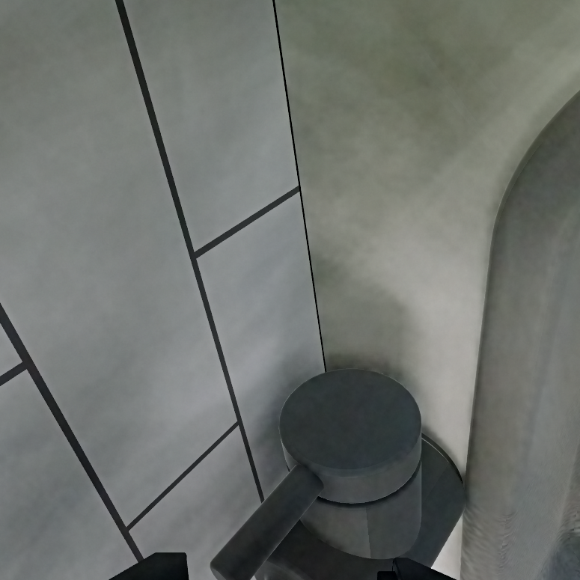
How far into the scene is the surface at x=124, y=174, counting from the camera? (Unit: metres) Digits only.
0.090

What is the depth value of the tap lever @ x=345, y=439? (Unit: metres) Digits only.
0.110

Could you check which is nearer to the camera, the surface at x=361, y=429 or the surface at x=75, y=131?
surface at x=75, y=131

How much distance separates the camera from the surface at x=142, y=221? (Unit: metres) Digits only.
0.095

